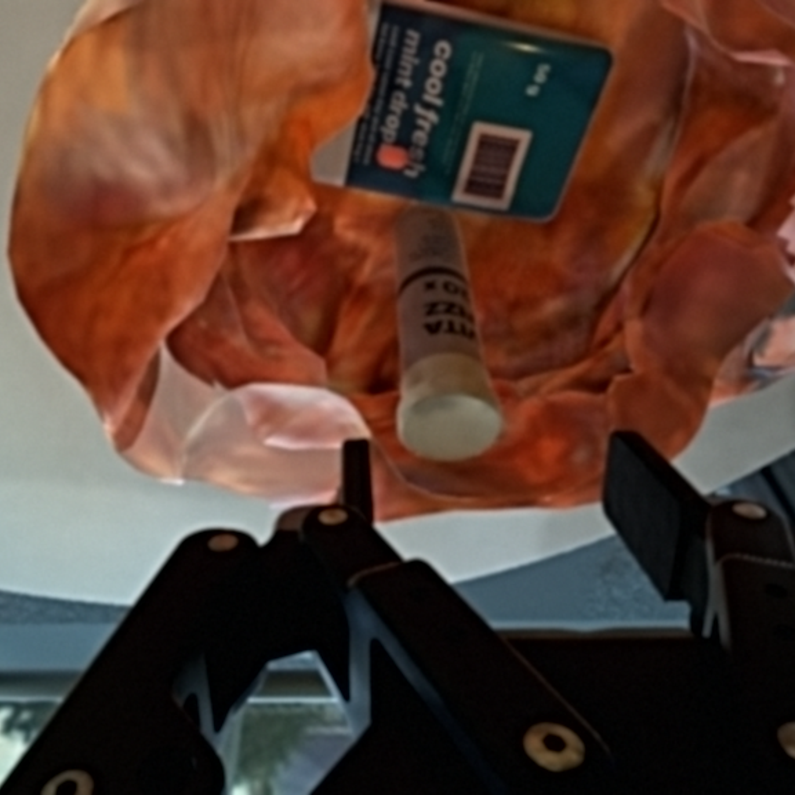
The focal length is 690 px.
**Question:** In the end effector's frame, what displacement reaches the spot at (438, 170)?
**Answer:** Left 2 mm, then up 64 mm, then forward 98 mm.

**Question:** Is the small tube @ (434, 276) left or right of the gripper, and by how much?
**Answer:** Left 2 mm.

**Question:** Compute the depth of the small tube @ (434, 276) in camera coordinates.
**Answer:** 249 mm.

